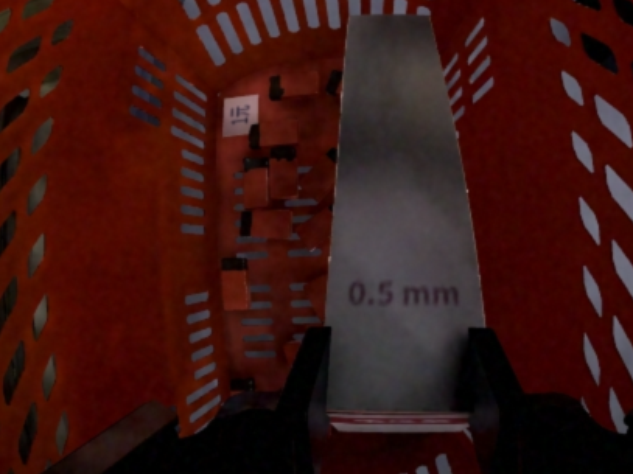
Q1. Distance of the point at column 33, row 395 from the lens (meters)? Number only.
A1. 0.149

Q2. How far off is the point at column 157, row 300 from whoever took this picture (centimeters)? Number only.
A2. 26.1

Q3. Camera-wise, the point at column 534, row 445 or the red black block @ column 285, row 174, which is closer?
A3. point at column 534, row 445

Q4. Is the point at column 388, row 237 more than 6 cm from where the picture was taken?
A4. Yep

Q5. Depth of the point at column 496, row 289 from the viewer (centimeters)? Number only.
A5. 22.4

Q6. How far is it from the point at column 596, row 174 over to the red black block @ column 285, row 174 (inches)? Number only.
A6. 9.5

